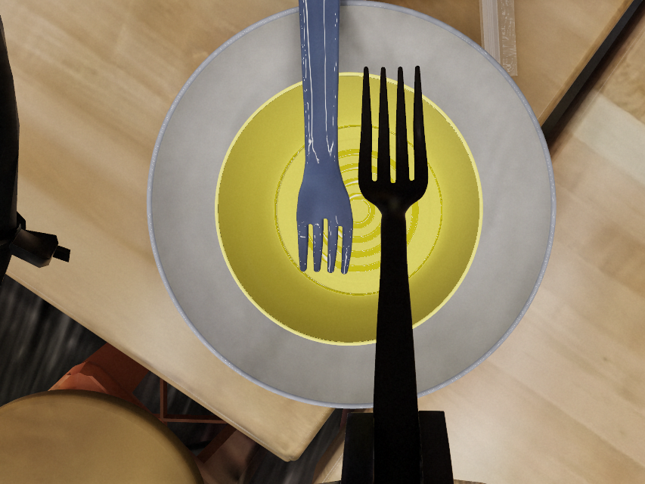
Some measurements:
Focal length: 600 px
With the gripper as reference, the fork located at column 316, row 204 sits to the left.
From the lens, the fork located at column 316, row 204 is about 29.0 centimetres away.
